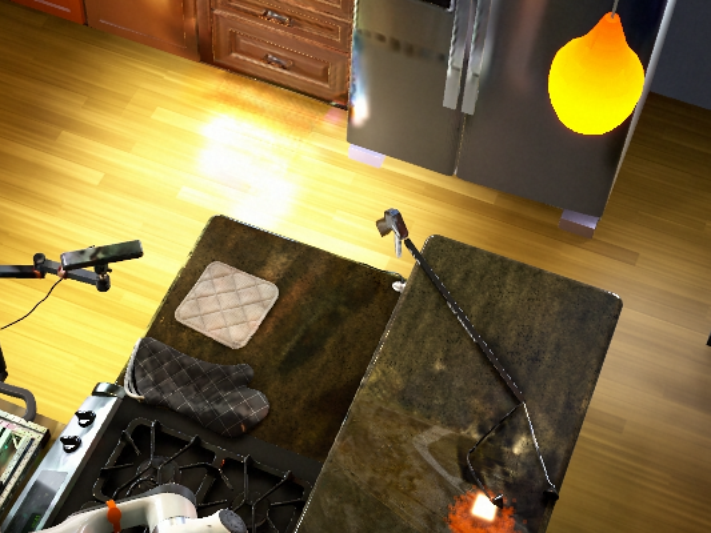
Query: Which sits closer to the camera, pixel column 671, row 463 or the dark quilted oven mitt located at column 172, row 380, in this frame?
Result: the dark quilted oven mitt located at column 172, row 380
Query: distance camera the grate located at column 120, row 447
Give it in m.
Result: 3.36m
Query: Calculate the distance from the grate located at column 120, row 447 to the dark quilted oven mitt located at column 172, row 380. Give it in m.
Result: 0.21m
Query: Check if the quilted pot holder located at column 226, row 317 is closer to camera than pixel column 111, row 517.
Result: no
